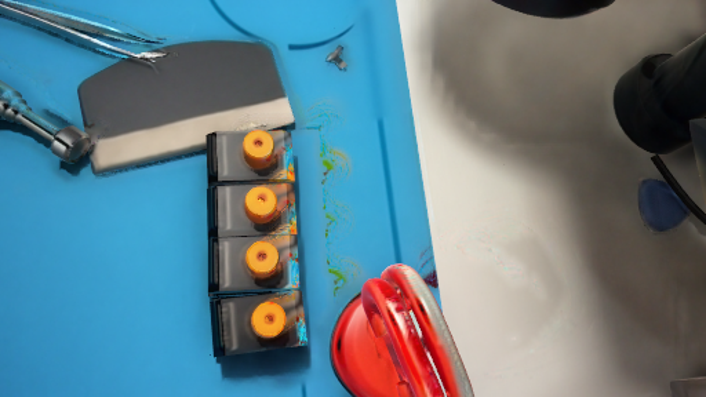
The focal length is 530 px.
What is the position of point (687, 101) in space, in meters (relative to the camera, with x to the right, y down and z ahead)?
(0.164, -0.048, 0.263)

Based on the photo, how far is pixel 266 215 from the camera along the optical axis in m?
0.21

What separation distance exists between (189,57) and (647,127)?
237 mm

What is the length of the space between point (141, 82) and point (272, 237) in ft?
0.34

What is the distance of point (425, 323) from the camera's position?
0.590 feet

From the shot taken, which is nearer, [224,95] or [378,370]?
[378,370]

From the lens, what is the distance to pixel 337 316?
241mm

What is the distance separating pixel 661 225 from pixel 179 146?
250 millimetres

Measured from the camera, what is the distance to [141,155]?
0.802 feet

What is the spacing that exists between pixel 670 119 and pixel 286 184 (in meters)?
0.20

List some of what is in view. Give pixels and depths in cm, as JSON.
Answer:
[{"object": "scraper", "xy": [152, 97], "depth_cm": 25.2}, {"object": "blue pick", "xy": [668, 207], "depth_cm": 28.9}, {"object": "black block", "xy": [257, 207], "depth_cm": 21.3}, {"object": "red suction cup", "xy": [410, 341], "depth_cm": 17.9}, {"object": "steel tweezers", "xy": [15, 8], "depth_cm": 24.5}]

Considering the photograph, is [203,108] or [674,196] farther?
[674,196]

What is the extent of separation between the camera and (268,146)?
221mm

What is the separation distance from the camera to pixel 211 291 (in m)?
0.22

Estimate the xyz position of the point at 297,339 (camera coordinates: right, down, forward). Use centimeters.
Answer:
(-2.2, 5.7, 21.4)

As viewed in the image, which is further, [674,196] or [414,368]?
[674,196]

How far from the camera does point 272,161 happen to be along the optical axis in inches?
9.14

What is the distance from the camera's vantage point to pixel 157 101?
9.92 inches
